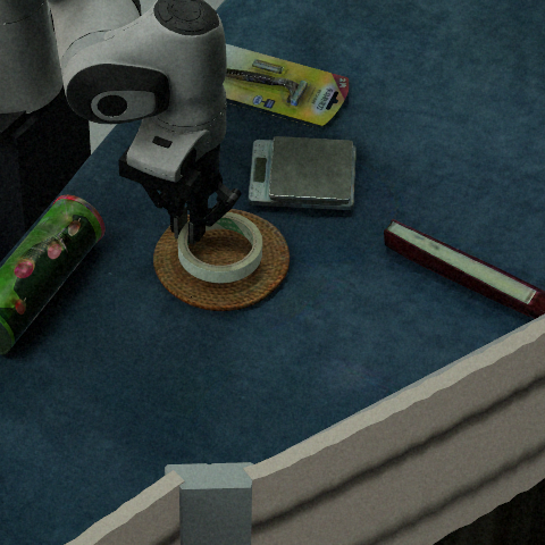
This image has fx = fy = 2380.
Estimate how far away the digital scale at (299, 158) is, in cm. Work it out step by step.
Physical size ≈ 12.7 cm
Edge pixels: (251, 169), (355, 175)
Apparent size = √((355 − 251)² + (175 − 169)²) = 104 px
Depth = focal length × physical size ÷ apparent size = 2380 × 12.7 ÷ 104 = 290.6 cm
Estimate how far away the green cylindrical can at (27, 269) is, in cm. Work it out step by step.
Physical size ≈ 6.7 cm
Edge pixels: (10, 255), (55, 293)
Apparent size = √((55 − 10)² + (293 − 255)²) = 59 px
Depth = focal length × physical size ÷ apparent size = 2380 × 6.7 ÷ 59 = 270.3 cm
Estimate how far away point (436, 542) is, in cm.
152.1
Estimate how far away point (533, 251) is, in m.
2.84
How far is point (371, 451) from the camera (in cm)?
139.1
